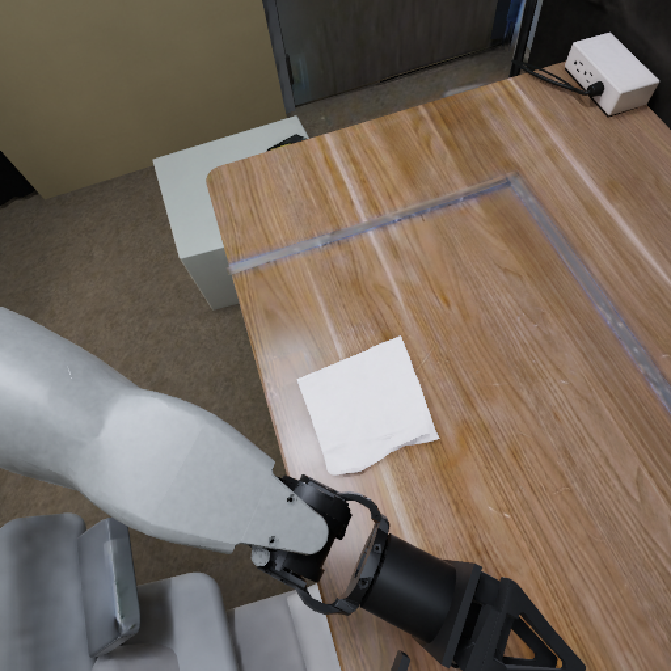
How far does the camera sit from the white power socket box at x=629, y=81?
769 mm
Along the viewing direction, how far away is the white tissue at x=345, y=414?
609 mm
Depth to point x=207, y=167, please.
1610 mm
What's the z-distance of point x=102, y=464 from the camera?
331 mm
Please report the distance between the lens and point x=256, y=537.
334 mm
